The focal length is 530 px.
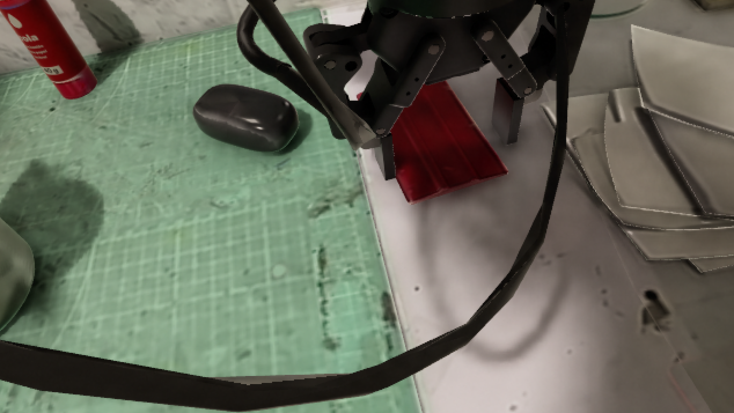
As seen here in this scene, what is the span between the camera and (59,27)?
1.177 ft

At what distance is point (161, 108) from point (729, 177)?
0.36 m

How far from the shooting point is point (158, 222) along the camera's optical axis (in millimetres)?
313

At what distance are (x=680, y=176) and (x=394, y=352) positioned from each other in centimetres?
18.1

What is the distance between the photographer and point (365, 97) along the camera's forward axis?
0.29 metres

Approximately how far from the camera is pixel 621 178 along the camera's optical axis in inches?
11.57

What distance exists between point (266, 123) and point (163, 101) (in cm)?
11.5

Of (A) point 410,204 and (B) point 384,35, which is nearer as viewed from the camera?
(B) point 384,35

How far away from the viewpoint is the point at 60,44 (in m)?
0.36

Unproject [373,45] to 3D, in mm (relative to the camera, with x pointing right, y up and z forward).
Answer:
(3, 76, 243)

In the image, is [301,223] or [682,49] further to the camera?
[682,49]

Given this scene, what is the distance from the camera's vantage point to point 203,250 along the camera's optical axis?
0.30 m

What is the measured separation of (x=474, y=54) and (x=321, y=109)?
13.7 cm

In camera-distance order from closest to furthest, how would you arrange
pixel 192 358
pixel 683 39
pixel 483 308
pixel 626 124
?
pixel 483 308, pixel 192 358, pixel 626 124, pixel 683 39

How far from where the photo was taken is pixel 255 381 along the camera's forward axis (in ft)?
0.30

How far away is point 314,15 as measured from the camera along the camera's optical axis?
428 mm

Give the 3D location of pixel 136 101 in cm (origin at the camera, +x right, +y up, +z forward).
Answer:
(-17.6, 8.0, 38.5)
